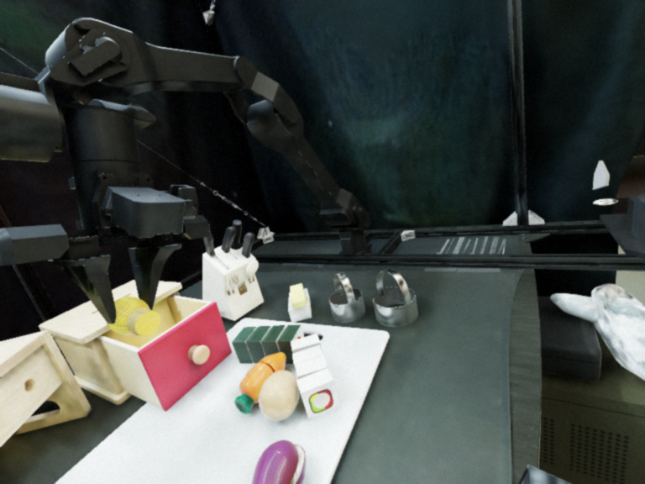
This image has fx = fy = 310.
Query: Would you say pixel 6,314 lies more than 13 inches from where the camera is? Answer in JSON.
Result: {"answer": true}
Query: Would you say the wooden box at 85,326 is behind the eggplant at 285,455, depth-wise, from the camera's view? Answer in JSON.
Result: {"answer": true}
Query: What's the camera depth reading for the crumpled bag at 623,339 in inches? Answer in JSON.
Result: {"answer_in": 18.1}
Query: How far away does the toy potato at 272,401 sit from the point where this was shot in inches? Answer in JSON.
Result: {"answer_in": 12.0}
Query: Depth-wise, pixel 71,149 or pixel 407,202: which comes first? Answer in JSON.
Result: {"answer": "pixel 71,149"}
Query: How far into the scene is pixel 156,139, counting from the camera in inches? Answer in JSON.
Result: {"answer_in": 30.1}
Query: Are the camera and pixel 74,303 separated by more than 60 inches? Answer in JSON.
Result: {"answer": false}
